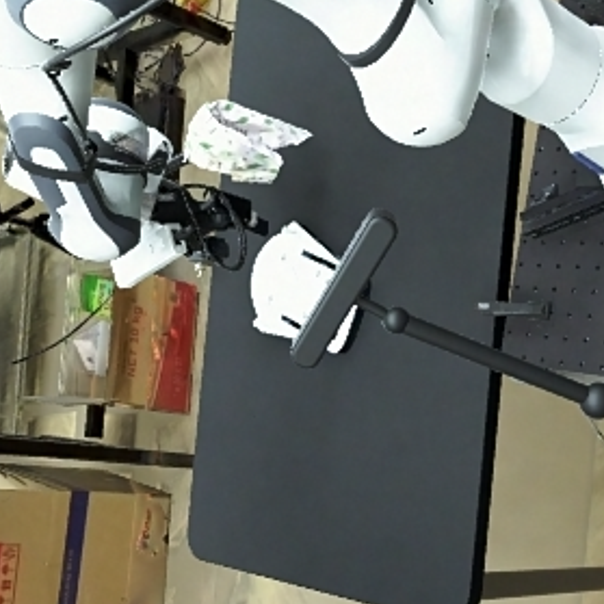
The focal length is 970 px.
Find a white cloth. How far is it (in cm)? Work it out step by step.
Pixel: (221, 128)
Edges: (190, 125), (281, 159)
Apparent span = √((281 − 190)² + (159 − 125)²) = 97 px
Real span ≈ 13.9 cm
Distance = focal length × real span / apparent span = 970 × 13.9 / 97 = 139.0 cm
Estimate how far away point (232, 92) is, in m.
1.80
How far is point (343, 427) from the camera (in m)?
1.51
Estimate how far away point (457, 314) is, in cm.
136.0
